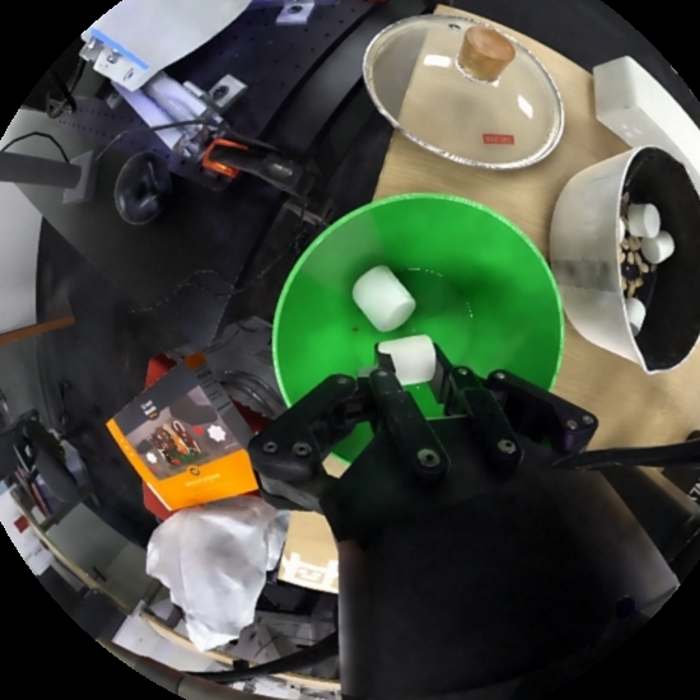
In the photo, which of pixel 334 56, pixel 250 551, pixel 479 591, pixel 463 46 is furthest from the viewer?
pixel 250 551

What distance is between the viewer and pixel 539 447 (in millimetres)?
78

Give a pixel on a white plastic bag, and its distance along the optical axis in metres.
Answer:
[210, 578], 0.339 metres

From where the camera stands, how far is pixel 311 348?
0.551 feet

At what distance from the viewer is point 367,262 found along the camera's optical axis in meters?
0.166

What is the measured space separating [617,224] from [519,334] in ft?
0.305

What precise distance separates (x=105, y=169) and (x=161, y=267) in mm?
182

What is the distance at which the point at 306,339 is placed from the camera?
16.2cm

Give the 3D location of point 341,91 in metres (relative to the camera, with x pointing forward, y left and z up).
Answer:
(0.171, 0.010, 0.225)

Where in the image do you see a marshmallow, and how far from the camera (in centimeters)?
(418, 367), 14.8 centimeters

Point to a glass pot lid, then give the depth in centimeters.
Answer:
(489, 108), 12.4 centimeters

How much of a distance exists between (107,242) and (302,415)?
32.8 cm

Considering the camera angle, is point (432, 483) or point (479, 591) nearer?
point (479, 591)

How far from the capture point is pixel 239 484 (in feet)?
1.453

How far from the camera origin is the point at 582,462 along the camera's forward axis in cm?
5.9

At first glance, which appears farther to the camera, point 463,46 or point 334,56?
point 334,56

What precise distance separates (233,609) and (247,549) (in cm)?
13.6

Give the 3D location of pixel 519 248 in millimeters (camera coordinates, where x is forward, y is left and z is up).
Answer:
(120, -87, 51)

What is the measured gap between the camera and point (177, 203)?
8.22 inches

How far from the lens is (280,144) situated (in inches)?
7.47
